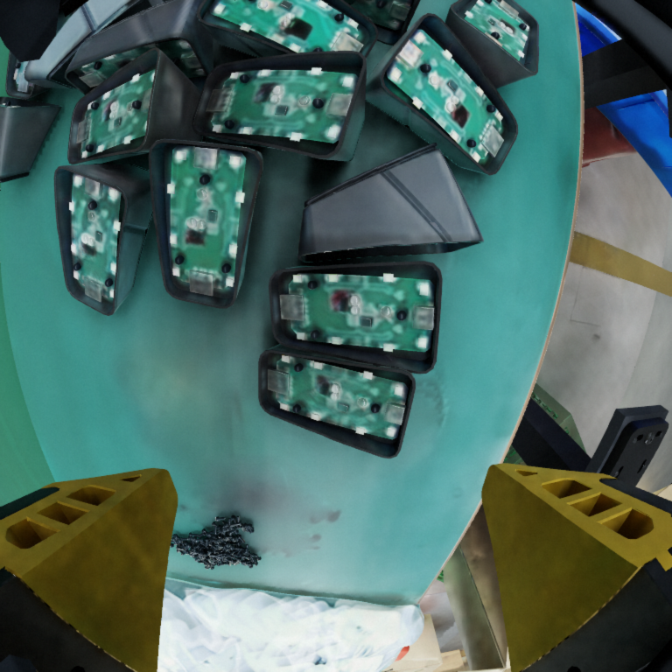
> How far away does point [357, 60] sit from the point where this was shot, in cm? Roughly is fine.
about 9 cm
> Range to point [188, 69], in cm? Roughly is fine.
about 10 cm
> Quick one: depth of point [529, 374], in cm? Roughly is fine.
about 18 cm
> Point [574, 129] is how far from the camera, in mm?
about 127 mm
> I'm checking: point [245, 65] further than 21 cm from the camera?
no
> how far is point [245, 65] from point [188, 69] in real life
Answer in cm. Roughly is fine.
about 3 cm
